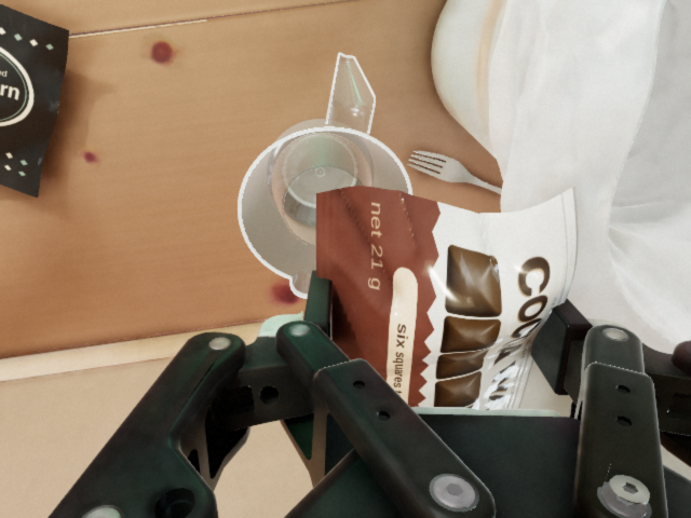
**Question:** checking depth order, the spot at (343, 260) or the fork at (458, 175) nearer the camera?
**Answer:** the spot at (343, 260)

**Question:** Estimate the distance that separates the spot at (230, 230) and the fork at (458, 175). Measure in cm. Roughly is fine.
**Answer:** about 24 cm

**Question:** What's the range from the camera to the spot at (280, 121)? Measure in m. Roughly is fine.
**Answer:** about 0.48 m

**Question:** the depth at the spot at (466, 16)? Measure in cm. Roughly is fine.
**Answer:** about 34 cm

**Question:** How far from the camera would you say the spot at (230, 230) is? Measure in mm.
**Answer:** about 516 mm

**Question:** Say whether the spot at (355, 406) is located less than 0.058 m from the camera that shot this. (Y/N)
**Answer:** N

